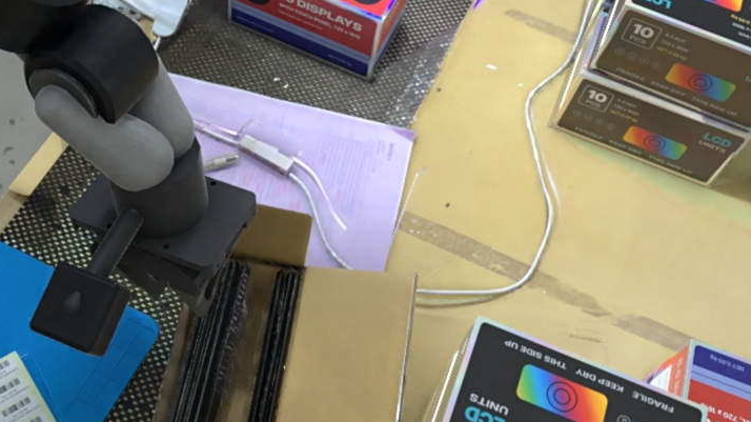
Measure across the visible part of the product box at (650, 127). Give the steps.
Actual size ≈ 19.5 cm
Edge pixels: (572, 64), (714, 179)
Size in the image = √((714 - 572)² + (179 - 64)²) = 183 px
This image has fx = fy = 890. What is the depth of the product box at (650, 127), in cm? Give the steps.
Depth = focal length · actual size / size in the image = 890 · 19.5 / 183 = 94.8 cm
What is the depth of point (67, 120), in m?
0.467
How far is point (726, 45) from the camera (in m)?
0.832
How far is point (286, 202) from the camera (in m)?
0.904
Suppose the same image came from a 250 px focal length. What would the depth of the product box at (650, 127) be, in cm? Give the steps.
Depth = focal length · actual size / size in the image = 250 · 19.5 / 183 = 26.6 cm
